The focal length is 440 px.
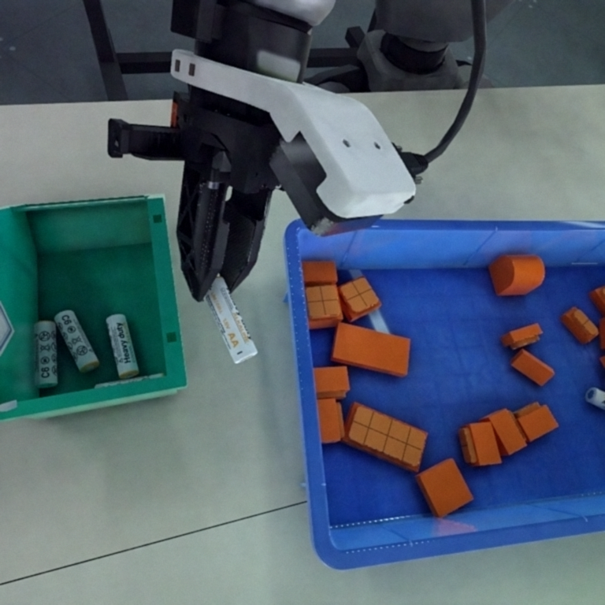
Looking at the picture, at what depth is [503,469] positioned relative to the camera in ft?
1.187

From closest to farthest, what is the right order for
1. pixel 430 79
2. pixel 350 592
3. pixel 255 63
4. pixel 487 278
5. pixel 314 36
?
1. pixel 255 63
2. pixel 350 592
3. pixel 487 278
4. pixel 430 79
5. pixel 314 36

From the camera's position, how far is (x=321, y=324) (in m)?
0.375

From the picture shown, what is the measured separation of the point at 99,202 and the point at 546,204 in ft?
1.496

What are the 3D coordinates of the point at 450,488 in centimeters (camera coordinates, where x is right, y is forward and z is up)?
(11.3, 33.4, -14.2)

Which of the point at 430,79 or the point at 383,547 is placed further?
the point at 430,79

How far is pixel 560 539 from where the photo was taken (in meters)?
0.353

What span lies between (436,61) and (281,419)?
1.763ft

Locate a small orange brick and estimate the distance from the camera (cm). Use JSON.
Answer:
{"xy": [587, 330], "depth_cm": 41.2}

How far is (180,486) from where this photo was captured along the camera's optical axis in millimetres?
321

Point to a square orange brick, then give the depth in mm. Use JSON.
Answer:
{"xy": [444, 478], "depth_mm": 337}

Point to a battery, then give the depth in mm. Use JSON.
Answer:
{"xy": [233, 335], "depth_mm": 241}

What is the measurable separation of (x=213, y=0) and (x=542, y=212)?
43.9 cm

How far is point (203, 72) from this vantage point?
17.0cm

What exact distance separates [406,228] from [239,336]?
191 millimetres

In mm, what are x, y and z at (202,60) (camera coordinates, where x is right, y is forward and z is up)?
(-39, 169, 94)

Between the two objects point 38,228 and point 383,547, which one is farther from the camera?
point 38,228

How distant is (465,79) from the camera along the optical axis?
671mm

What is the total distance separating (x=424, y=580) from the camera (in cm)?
32.5

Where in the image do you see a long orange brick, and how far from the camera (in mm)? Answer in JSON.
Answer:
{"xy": [381, 435], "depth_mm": 341}

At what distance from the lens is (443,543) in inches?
10.85
